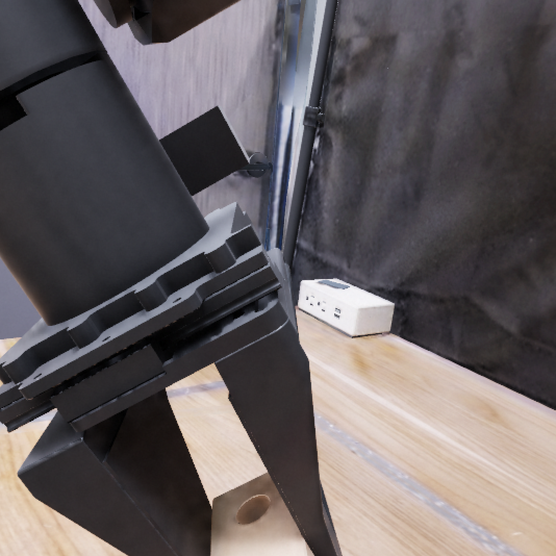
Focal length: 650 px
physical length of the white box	15.3 centimeters.
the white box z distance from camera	90.8 centimeters.
